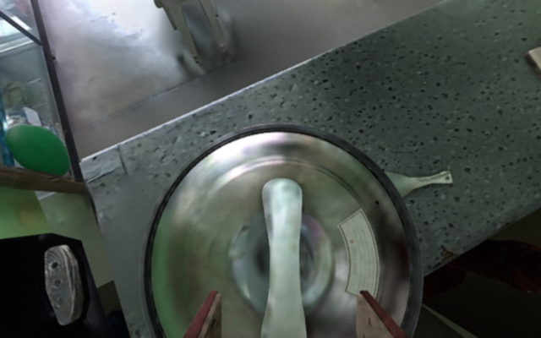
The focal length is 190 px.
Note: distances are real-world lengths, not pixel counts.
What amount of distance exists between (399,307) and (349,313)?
0.057 metres

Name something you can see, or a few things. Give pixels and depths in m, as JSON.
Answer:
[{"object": "rice cooker pot", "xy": [417, 270], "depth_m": 0.206}]

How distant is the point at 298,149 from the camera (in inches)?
8.41

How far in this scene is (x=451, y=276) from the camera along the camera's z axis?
0.998m

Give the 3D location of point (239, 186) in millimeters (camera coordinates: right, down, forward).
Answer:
(-32, 18, 195)

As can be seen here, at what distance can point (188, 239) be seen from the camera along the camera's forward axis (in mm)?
187

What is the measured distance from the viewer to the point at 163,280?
18.8cm

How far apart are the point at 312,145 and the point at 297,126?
0.036 m

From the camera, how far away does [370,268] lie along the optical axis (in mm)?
180

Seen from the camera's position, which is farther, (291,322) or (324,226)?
(324,226)

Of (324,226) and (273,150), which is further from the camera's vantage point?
(273,150)

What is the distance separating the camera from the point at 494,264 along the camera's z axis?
583 mm

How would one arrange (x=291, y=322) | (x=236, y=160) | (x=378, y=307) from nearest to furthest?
(x=378, y=307)
(x=291, y=322)
(x=236, y=160)

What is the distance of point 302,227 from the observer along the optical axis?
0.627 feet

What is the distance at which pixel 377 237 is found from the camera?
7.48 inches

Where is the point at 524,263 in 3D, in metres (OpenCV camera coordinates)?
(0.712, 0.264, 0.535)

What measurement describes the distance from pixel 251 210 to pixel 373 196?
5.12 inches

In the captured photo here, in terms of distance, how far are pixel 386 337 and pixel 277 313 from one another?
0.102m
